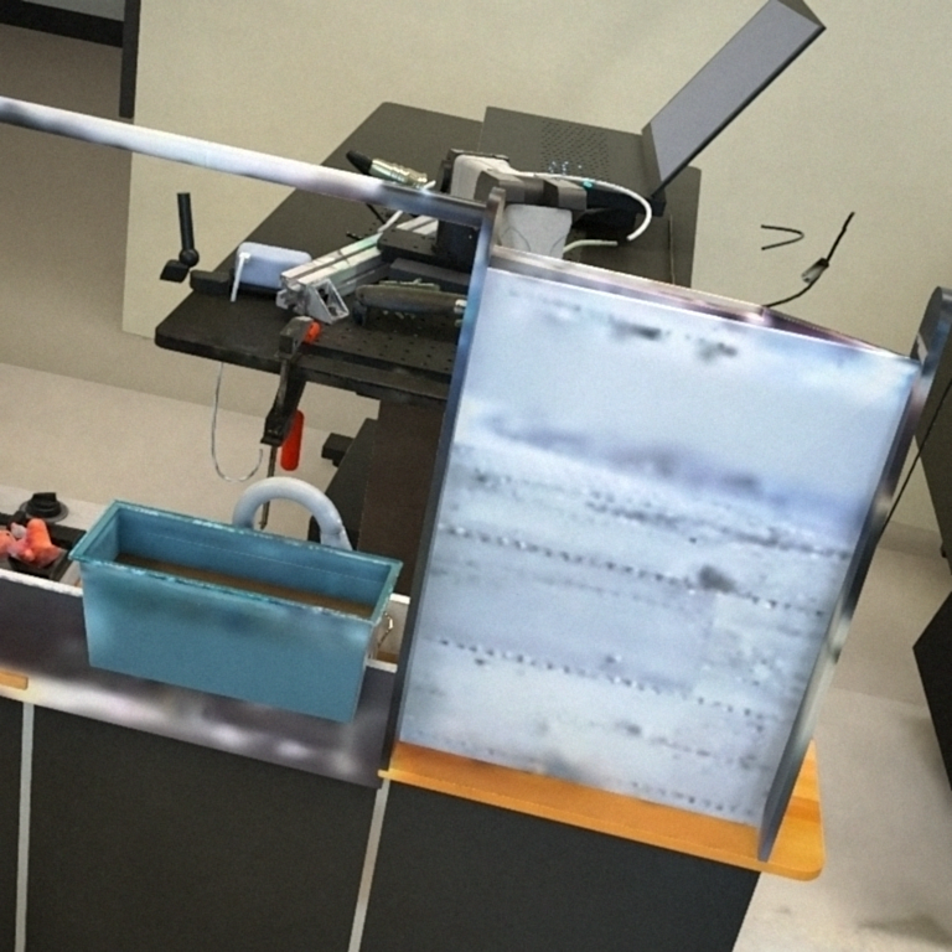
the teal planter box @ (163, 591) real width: 0.14 m
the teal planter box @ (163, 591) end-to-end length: 0.25 m
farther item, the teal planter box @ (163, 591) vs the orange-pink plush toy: the orange-pink plush toy
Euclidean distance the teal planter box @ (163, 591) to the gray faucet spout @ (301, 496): 0.14 m
